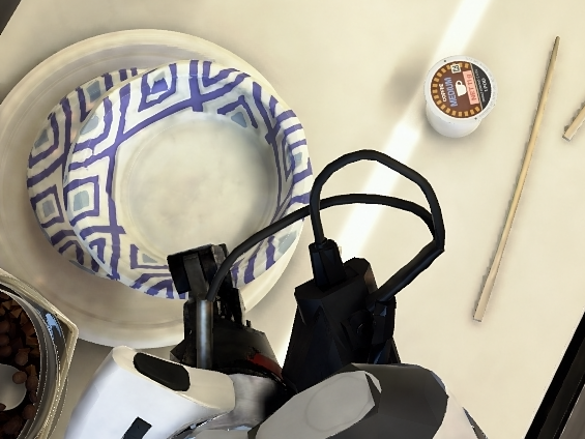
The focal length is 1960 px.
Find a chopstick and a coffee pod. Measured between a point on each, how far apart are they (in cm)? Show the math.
Chopstick: at (520, 186), depth: about 135.9 cm
Coffee pod: at (463, 86), depth: about 133.5 cm
Offset across the image: about 7.9 cm
Depth offset = 135.9 - 133.5 = 2.4 cm
Distance = sqrt(offset across the image^2 + depth offset^2) = sqrt(7.9^2 + 2.4^2) = 8.3 cm
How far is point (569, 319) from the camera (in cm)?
133.9
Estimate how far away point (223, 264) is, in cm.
102.4
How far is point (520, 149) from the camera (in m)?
1.372
